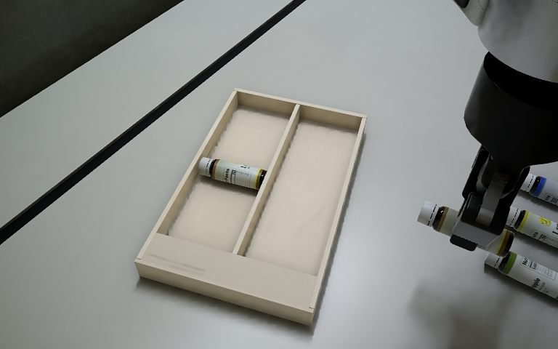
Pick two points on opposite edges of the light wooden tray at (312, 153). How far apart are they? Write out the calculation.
Physical size ≈ 17.8 cm
Opposite edges: (182, 178), (339, 221)
Size in pixels = √((339 - 182)² + (221 - 178)²) = 163 px
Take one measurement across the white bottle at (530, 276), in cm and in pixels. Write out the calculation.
Physical size ≈ 2.4 cm
Opposite edges: (527, 284), (537, 263)
Size in pixels = √((537 - 527)² + (284 - 263)²) = 23 px
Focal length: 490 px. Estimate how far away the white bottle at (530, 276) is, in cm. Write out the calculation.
Depth = focal length · physical size / size in pixels = 490 · 2.4 / 23 = 51.1 cm
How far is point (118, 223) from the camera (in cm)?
53.2
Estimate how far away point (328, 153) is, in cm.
60.3
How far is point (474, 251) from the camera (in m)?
0.516
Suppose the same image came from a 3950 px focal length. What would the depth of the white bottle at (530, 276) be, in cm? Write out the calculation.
Depth = focal length · physical size / size in pixels = 3950 · 2.4 / 23 = 412.2 cm
